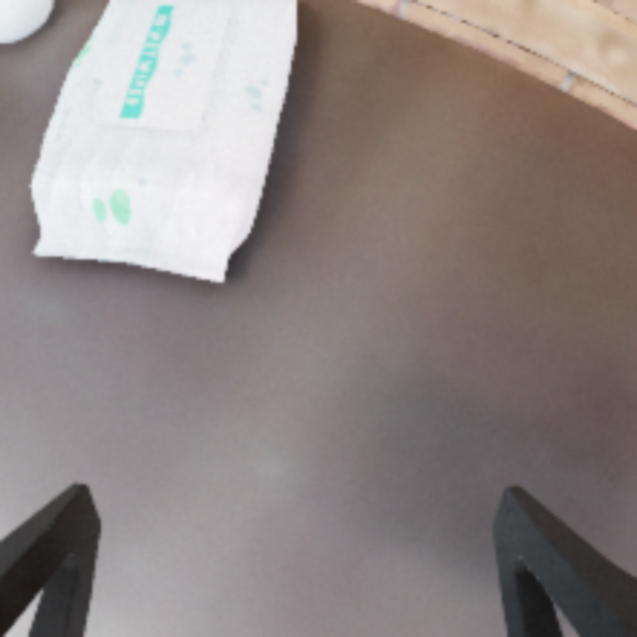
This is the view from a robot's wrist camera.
### From where the camera sits, does pixel column 456, row 211 lie nearer than pixel column 125, row 531?
(A) Yes
(B) No
B

### From where the camera sits, does pixel column 459, row 335 lie nearer than pixel column 53, row 59?
(A) No
(B) Yes
B

### From where the camera sits, does pixel column 554, row 479 lie nearer than pixel column 44, row 108?
(A) Yes
(B) No
A

### What's the straight distance from pixel column 44, row 108 over to pixel column 456, row 211?
(A) 168 mm
(B) 404 mm
(C) 261 mm
(D) 626 mm
C

### Please determine how far apart pixel column 125, row 531 and pixel column 459, row 335 are.
(A) 183 mm
(B) 656 mm
(C) 1242 mm
(D) 346 mm
A

### I want to know how far pixel column 171, row 376 is from the camera.
(A) 264 mm
(B) 395 mm
(C) 177 mm
A

### Roughly how far is pixel column 554, row 479 from pixel column 53, row 59 in the actual scene?
(A) 395 mm
(B) 865 mm
A

